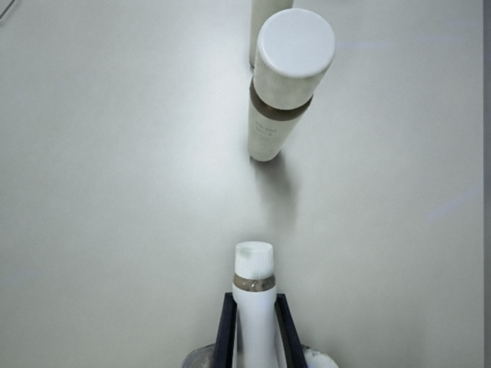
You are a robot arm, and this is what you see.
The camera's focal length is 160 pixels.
If I'm looking through this camera, how far away is the small bottle at (275, 112)?
5.5 cm
Tell me if the small bottle at (275, 112) would slide into a 4 cm opening without touching the sides.
Yes
